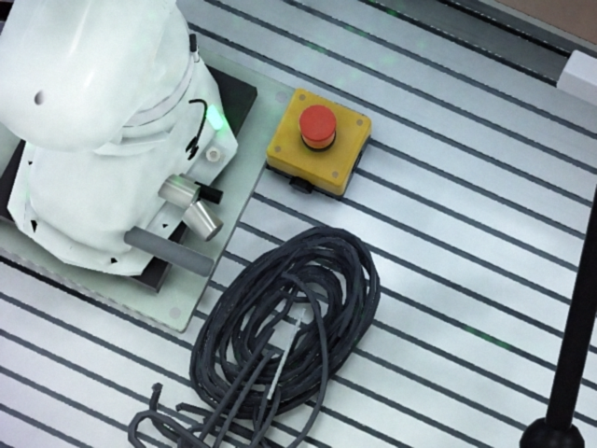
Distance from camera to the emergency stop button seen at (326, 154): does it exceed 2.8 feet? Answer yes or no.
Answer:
yes
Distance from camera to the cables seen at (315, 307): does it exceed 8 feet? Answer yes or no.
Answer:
no
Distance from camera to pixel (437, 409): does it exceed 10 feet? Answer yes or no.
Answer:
no
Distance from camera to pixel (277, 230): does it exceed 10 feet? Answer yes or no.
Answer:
no
